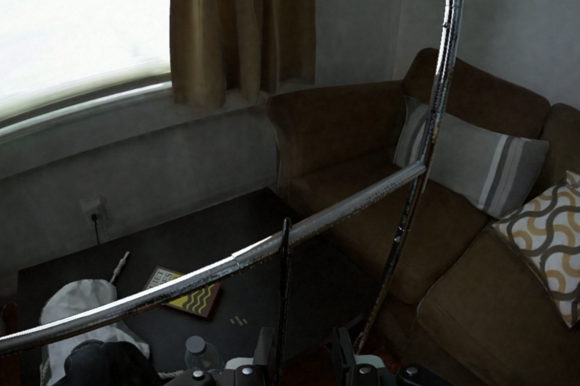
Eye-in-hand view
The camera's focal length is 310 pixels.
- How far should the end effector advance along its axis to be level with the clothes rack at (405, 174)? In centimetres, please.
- 24.5cm or so.
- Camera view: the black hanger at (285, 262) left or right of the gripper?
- From what I can see, left.
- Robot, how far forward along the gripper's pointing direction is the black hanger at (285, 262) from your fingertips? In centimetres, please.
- Roughly 13.5cm ahead of the tips.
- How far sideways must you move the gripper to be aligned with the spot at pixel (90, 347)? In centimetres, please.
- 27.5cm left to line up with the spot at pixel (90, 347).
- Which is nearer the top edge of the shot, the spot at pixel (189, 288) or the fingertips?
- The spot at pixel (189, 288) is nearer the top of the shot than the fingertips.
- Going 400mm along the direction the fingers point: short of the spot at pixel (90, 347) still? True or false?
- false
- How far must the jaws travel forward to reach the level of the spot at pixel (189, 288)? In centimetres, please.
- It's 8.8cm.
